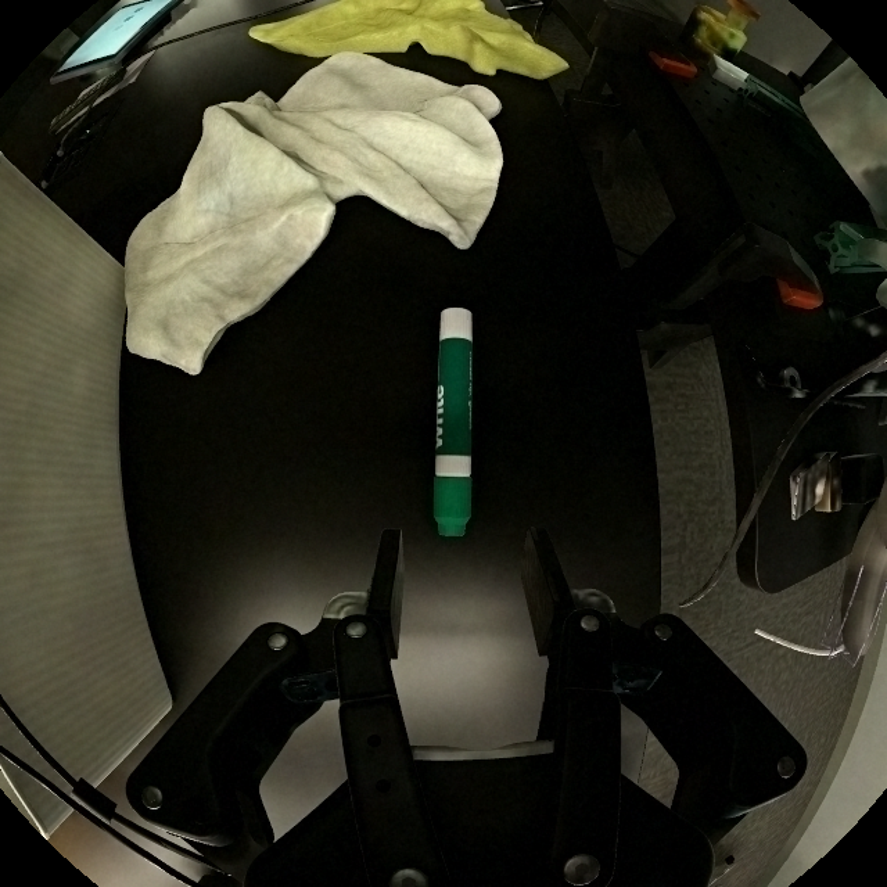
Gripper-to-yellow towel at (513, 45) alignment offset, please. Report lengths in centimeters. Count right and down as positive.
[5.4, -31.3]
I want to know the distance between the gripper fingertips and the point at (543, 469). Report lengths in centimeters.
10.6
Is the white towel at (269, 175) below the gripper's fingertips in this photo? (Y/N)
N.
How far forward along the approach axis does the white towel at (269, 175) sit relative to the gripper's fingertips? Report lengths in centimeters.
14.5
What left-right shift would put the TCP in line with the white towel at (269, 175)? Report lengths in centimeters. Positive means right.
-11.9
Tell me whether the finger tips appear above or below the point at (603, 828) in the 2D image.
Above.
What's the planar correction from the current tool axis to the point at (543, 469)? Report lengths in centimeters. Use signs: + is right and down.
[5.0, 2.1]
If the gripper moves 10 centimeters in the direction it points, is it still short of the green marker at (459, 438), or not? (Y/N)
N.
